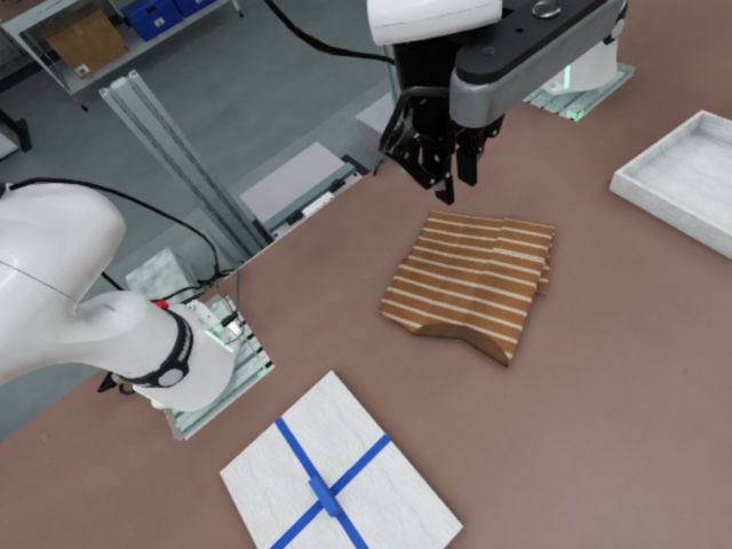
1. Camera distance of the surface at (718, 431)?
507 mm
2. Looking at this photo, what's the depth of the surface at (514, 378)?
607 mm
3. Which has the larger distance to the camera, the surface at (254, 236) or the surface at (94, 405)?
The surface at (254, 236)
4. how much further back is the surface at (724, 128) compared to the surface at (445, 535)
216 mm
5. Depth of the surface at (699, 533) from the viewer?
460 mm
